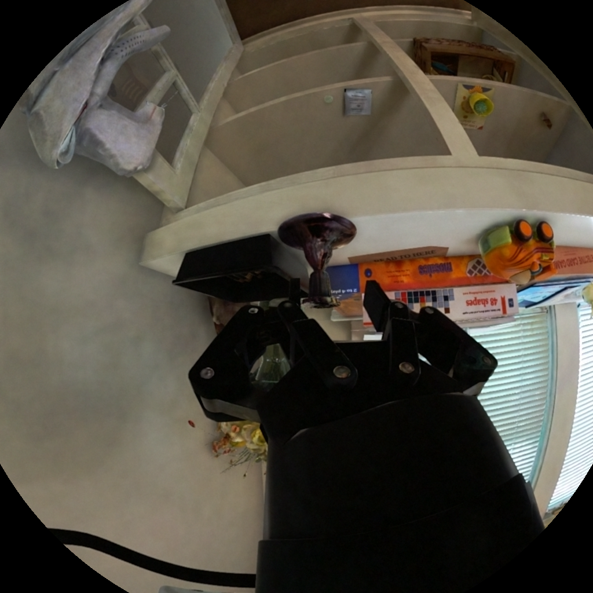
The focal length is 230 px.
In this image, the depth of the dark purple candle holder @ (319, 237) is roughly 25.3 cm.
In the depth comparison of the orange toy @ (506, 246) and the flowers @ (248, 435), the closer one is the orange toy.
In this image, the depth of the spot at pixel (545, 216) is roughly 15.9 cm.
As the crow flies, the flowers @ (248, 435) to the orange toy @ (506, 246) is 56.2 cm.
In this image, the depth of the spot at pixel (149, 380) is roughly 36.0 cm.
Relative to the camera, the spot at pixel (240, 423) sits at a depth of 49.9 cm.
